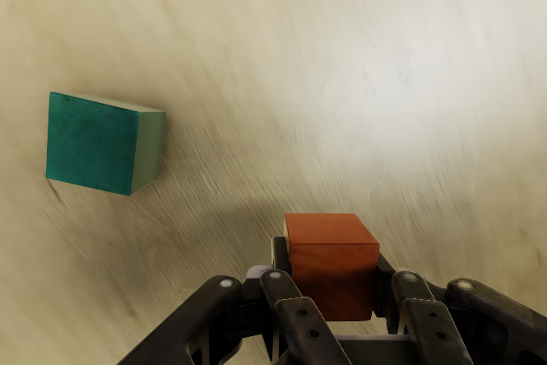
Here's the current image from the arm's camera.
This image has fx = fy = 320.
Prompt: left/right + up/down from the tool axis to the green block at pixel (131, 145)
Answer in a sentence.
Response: The alignment correction needed for the green block at pixel (131, 145) in the gripper's own frame is 4.1 inches left and 2.1 inches up.

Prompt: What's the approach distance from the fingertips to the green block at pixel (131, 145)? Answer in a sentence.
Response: Ignoring sideways offset, the green block at pixel (131, 145) is ahead of the fingertips along the gripper's pointing direction by 1.2 inches.

